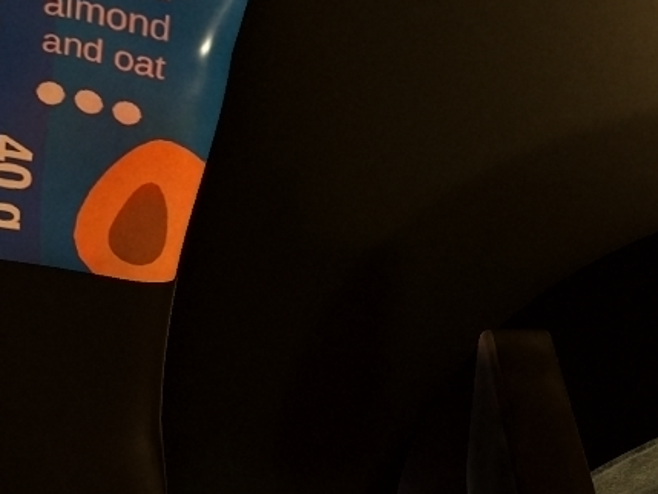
Question: At what distance from the camera does the point at (31, 444) appear? Use a full sentence.
Answer: The depth at the point at (31, 444) is 252 mm.

Question: At what distance from the camera does the point at (154, 433) appear? Use a full sentence.
Answer: The depth at the point at (154, 433) is 255 mm.

Question: At what distance from the camera does the point at (181, 121) appear? Use a full sentence.
Answer: The depth at the point at (181, 121) is 215 mm.

Question: At what distance from the camera does the point at (210, 470) appear? Use a full sentence.
Answer: The depth at the point at (210, 470) is 279 mm.

Question: At what distance from the camera does the point at (589, 427) appear? Use a full sentence.
Answer: The depth at the point at (589, 427) is 225 mm.

Question: At what distance from the camera does the point at (525, 46) appear? Use a full sentence.
Answer: The depth at the point at (525, 46) is 228 mm.

Question: From where this photo was taken, how far away is the point at (598, 476)? Use a full sentence.
Answer: The camera sees the point at (598, 476) at a depth of 218 mm.

